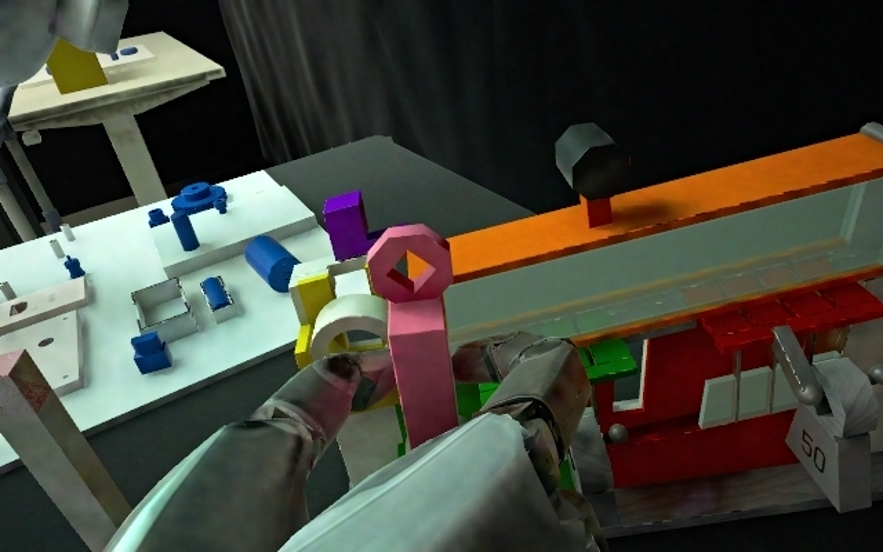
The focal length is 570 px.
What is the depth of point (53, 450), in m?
0.17
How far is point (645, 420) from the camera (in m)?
0.29
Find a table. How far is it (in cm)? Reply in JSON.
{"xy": [122, 101], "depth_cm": 156.1}
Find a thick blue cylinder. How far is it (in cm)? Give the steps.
Pixel: (268, 249)
Opposite edges: (260, 277), (285, 248)
Size in the image = sqrt((285 - 260)^2 + (277 - 248)^2) = 38 px
Physical size ≈ 3.1 cm
Distance = focal length * physical size / size in the image = 570 * 3.1 / 38 = 46.5 cm
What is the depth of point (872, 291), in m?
0.23
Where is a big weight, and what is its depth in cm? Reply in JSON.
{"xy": [842, 478], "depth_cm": 21.0}
